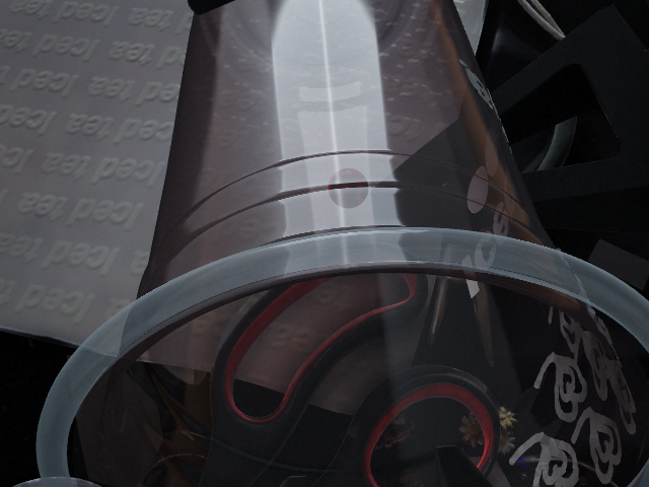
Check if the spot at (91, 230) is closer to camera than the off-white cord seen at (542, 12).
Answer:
Yes.
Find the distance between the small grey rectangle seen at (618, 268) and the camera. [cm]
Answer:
28 cm.
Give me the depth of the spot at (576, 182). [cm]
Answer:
17 cm.
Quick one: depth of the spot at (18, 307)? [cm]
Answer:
26 cm.
